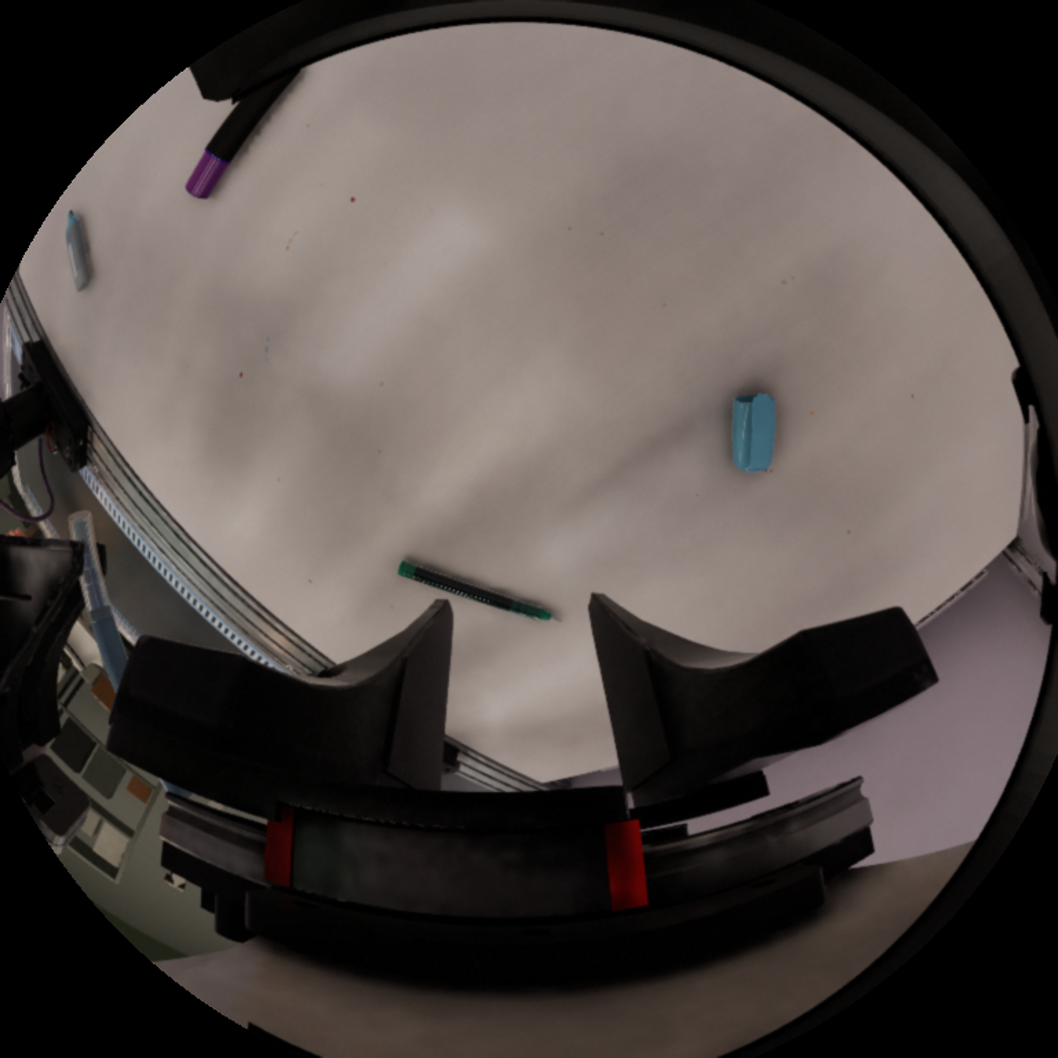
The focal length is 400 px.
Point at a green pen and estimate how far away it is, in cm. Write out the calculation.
Location: (419, 576)
Opposite edges: (399, 567), (554, 619)
Span in pixels = sqrt((554 - 399)^2 + (619 - 567)^2) = 163 px
Actual span ≈ 11.7 cm
Depth = focal length * actual span / span in pixels = 400 * 11.7 / 163 = 28.7 cm
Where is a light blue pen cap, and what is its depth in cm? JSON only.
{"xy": [745, 449], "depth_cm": 19.1}
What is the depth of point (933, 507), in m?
0.200
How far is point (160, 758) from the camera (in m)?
0.022
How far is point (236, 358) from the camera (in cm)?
19.9
